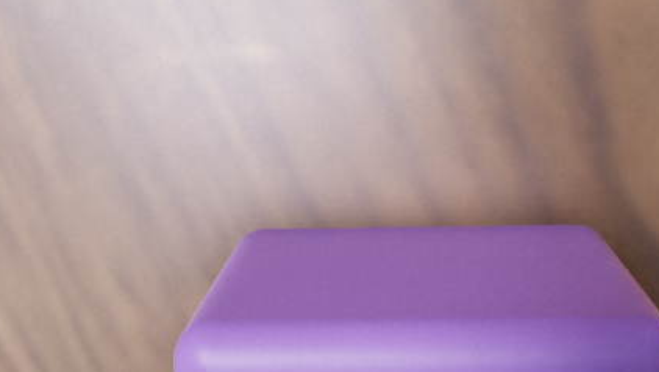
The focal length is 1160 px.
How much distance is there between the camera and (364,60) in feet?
0.421

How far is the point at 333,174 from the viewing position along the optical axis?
13.1 centimetres

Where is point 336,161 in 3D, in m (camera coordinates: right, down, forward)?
(0.001, -0.003, 0.131)

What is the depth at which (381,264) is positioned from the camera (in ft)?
0.366

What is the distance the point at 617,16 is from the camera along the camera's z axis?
0.126 m

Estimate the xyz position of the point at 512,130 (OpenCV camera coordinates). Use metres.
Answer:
(0.020, -0.006, 0.129)

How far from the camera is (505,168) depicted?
0.130 metres

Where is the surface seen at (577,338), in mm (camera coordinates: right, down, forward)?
(20, 12, 91)

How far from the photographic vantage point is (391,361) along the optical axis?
0.091 metres

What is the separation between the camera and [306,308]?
0.319 ft

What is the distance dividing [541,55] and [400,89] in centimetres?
1.6

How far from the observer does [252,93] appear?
5.11 inches

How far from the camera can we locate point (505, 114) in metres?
0.129
